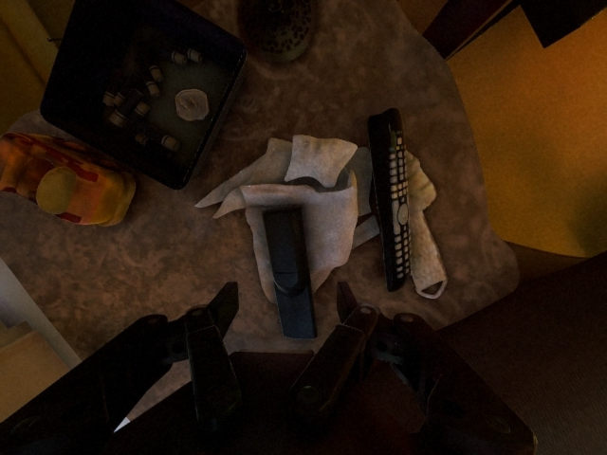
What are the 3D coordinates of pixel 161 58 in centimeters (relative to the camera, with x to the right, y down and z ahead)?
(-17.3, -20.7, 27.3)

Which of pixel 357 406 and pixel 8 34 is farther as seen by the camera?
pixel 8 34

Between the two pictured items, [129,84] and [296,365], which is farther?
[129,84]

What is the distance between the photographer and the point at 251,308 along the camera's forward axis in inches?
13.01

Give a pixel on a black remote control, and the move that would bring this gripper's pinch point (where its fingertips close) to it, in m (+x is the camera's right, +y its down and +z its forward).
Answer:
[303,327], offset (0.012, 0.093, 0.145)

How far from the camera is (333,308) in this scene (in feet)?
1.081

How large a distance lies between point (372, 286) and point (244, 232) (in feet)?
0.653

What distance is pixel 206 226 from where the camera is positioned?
1.018 feet

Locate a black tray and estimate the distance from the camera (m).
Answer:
(85, 59), 0.248 m

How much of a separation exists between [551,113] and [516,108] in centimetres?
13.1

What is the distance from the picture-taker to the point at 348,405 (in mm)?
66

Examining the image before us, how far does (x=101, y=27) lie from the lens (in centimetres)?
24.6

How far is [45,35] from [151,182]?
1009mm

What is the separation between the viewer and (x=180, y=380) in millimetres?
352

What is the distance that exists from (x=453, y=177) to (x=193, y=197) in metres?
0.350

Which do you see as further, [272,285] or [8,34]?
[8,34]

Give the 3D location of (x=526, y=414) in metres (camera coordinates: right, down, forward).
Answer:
(0.224, 0.188, 0.224)

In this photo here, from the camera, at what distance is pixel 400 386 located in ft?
0.962

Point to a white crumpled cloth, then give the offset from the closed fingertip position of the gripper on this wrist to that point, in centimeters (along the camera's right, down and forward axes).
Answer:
[321,167], offset (2.9, -10.6, 5.8)

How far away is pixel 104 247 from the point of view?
0.316 m
